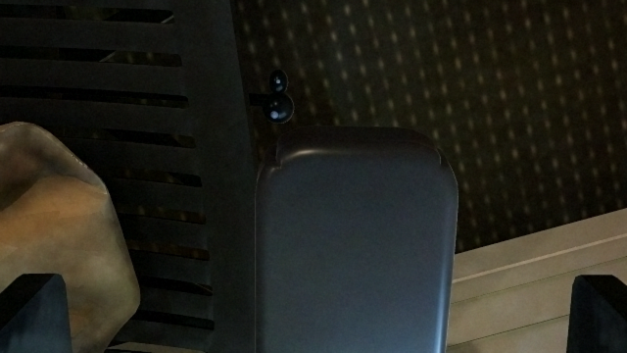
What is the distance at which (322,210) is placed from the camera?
16.9cm

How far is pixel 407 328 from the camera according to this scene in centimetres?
17.9

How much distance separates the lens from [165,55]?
832mm

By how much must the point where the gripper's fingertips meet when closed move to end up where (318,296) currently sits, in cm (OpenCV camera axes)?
(0.1, 0.8, 4.4)

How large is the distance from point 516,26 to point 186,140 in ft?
1.419

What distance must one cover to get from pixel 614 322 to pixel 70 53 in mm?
678

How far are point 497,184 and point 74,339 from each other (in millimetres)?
646

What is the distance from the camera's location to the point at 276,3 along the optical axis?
83.1cm

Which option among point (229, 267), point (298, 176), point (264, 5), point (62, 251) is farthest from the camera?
point (264, 5)

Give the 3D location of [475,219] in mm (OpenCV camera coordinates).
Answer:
(214, 56, 916)

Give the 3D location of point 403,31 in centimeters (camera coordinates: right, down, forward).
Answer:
(11.0, -17.8, 85.5)

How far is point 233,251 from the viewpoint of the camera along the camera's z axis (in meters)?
0.442

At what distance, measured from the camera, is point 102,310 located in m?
0.408

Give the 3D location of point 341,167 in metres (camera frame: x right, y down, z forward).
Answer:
(0.007, -0.002, 0.167)

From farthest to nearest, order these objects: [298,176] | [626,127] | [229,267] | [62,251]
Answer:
[626,127], [229,267], [62,251], [298,176]

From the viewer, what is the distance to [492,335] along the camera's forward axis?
0.584 metres

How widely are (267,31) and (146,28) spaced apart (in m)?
0.432

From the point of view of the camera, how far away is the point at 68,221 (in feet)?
1.332

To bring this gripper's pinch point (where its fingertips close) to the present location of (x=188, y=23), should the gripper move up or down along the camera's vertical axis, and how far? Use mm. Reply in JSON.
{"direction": "up", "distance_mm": 112}

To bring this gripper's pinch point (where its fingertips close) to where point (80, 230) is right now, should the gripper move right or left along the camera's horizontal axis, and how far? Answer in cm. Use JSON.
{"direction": "left", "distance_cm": 13.7}

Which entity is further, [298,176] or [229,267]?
[229,267]

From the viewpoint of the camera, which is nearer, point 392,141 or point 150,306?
point 392,141

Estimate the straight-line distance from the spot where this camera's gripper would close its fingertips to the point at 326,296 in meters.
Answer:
0.044

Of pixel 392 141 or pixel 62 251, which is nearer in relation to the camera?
pixel 392 141

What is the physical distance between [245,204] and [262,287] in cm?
25.6

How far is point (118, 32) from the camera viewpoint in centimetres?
42.1

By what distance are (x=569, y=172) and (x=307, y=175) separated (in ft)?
2.666
